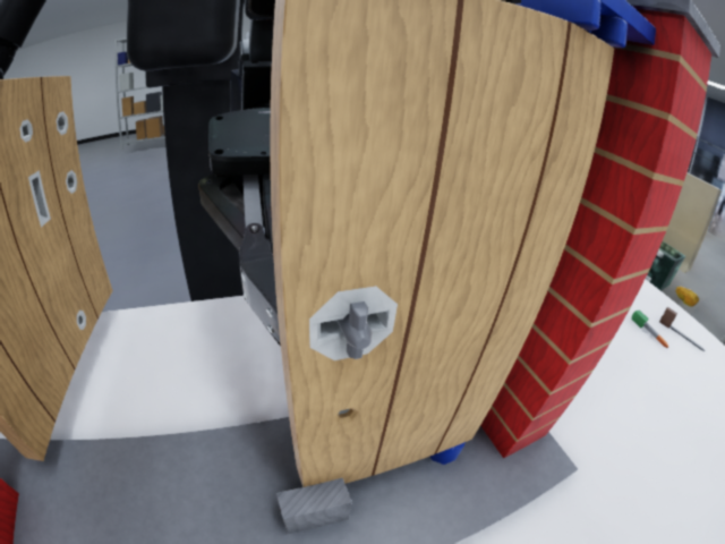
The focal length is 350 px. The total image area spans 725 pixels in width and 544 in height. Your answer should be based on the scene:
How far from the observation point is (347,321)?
0.290 ft

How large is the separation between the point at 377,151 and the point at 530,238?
6.0cm

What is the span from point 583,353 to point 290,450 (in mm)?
164

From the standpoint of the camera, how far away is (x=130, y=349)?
237 mm

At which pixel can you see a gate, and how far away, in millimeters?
[384, 98], 61 millimeters

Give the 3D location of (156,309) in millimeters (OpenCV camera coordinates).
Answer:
(-191, 35, 283)

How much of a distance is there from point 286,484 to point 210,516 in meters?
0.046

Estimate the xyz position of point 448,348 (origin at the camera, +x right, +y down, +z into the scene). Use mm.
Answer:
(29, 26, 112)

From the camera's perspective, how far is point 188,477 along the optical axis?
6.00 inches

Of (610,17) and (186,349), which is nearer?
(610,17)

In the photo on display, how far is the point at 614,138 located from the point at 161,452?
0.890 ft

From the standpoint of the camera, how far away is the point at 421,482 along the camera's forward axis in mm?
167

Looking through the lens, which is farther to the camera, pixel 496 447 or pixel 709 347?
pixel 709 347

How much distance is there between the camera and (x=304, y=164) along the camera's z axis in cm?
6.3

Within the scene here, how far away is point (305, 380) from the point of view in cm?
9.6

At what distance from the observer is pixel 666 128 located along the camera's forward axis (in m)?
0.078

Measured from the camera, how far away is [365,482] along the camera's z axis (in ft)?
0.545

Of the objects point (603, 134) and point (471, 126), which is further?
point (603, 134)
